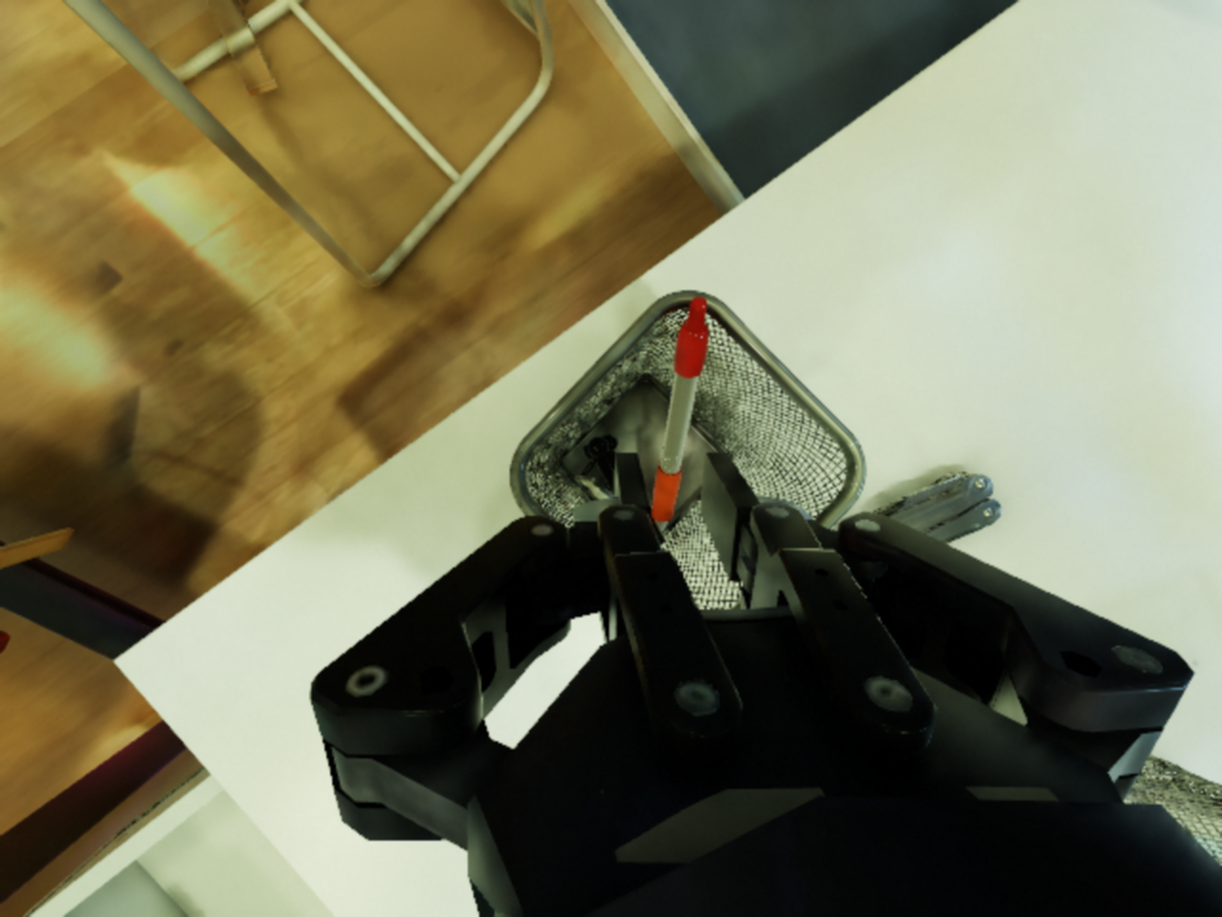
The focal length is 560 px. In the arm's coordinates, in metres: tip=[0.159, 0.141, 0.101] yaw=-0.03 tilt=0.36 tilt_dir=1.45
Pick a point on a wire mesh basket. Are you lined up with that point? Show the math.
Wire mesh basket: pixel (642, 434)
Going straight down, the gripper lands at: (623, 465)
Error right in the image ≈ 0.010 m
Error up in the image ≈ 0.017 m
Image right, in the arm's axes = (cos(yaw), sin(yaw)) = (cos(-0.03), sin(-0.03)) = (1.000, -0.030)
Image up, in the arm's axes = (-sin(yaw), cos(yaw)) = (0.030, 1.000)
Move = error right × image right + error up × image up = 0.010 × (1.000, -0.030) + 0.017 × (0.030, 1.000) = (0.011, 0.017) m
New position = tip + move = (0.159, 0.141) + (0.011, 0.017) = (0.170, 0.158) m
Distance to move = √(0.011² + 0.017²) = 0.02025 m
Lined up (within 0.02 m)? 0.02025 ≥ 0.02, so no
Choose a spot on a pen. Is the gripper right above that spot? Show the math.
Pen: pixel (694, 352)
Going straight down, the gripper lands at: (623, 465)
Error right in the image ≈ 0.013 m
Error up in the image ≈ 0.044 m
Image right, in the arm's axes = (cos(yaw), sin(yaw)) = (cos(-0.03), sin(-0.03)) = (1.000, -0.030)
Image up, in the arm's axes = (-sin(yaw), cos(yaw)) = (0.030, 1.000)
Move = error right × image right + error up × image up = 0.013 × (1.000, -0.030) + 0.044 × (0.030, 1.000) = (0.014, 0.044) m
New position = tip + move = (0.159, 0.141) + (0.014, 0.044) = (0.173, 0.185) m
Distance to move = √(0.014² + 0.044²) = 0.046 m
Lined up (within 0.02 m)? 0.046 ≥ 0.02, so no
